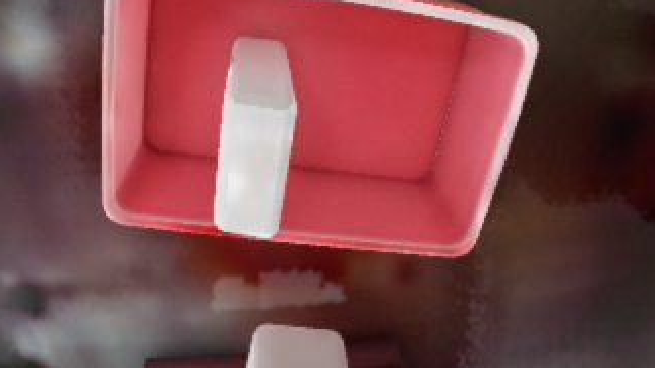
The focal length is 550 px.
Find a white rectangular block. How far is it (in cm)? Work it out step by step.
Location: (259, 190)
Edges: (221, 133), (290, 141)
Size in pixels = √((290 − 221)² + (141 − 133)²) = 69 px
Physical size ≈ 2.0 cm
Depth = focal length × physical size / size in pixels = 550 × 2.0 / 69 = 15.9 cm
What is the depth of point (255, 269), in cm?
28.1
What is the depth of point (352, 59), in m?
0.224
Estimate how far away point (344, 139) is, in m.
0.242
